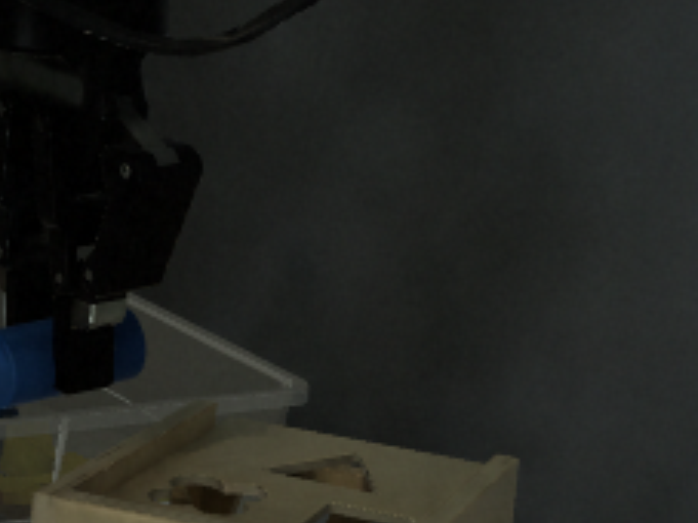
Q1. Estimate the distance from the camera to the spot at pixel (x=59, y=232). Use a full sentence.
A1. From where the picture was taken, the spot at pixel (x=59, y=232) is about 81 centimetres away.

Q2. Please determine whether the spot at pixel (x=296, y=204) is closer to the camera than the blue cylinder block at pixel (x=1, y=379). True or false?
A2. false

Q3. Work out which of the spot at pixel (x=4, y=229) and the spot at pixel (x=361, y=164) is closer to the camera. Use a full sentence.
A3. Of the two, the spot at pixel (x=4, y=229) and the spot at pixel (x=361, y=164), the one nearest the camera is the spot at pixel (x=4, y=229).

